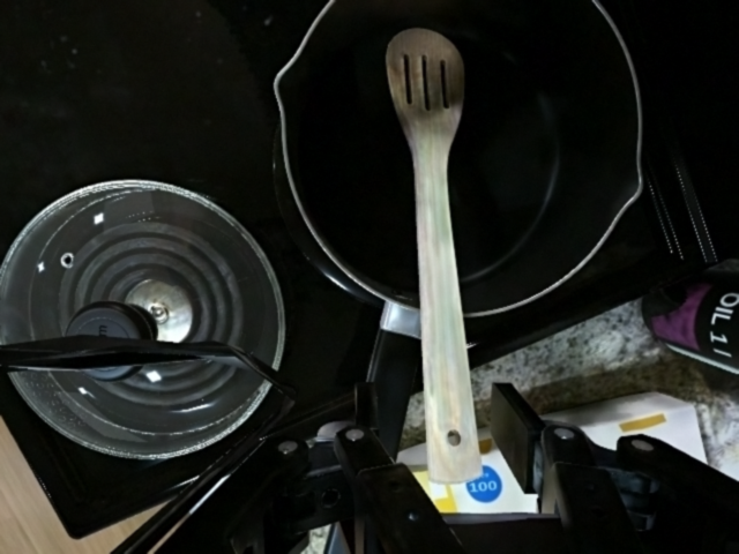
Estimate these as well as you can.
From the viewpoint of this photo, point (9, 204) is 32.5 cm away.
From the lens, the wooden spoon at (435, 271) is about 24.6 cm away.
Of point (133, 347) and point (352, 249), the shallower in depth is point (133, 347).
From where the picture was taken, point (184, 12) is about 31.8 cm away.
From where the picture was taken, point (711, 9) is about 28.0 cm away.
